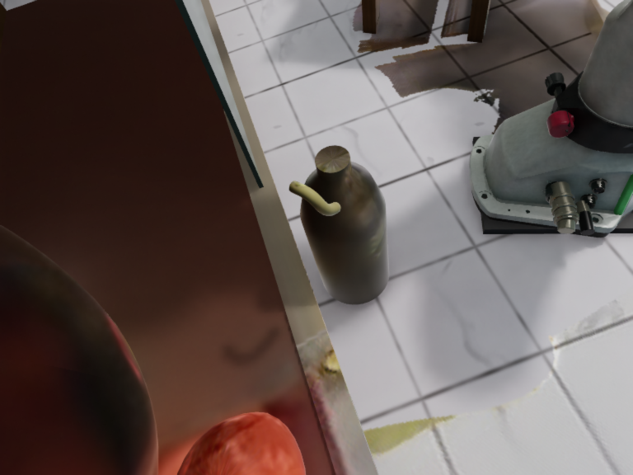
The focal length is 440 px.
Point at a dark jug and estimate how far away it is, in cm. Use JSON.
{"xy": [330, 202], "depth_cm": 40.8}
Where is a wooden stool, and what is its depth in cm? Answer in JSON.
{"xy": [476, 14], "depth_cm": 75.3}
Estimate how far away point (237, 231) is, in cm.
56.6
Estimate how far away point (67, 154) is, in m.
0.698
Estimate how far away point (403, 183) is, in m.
0.660
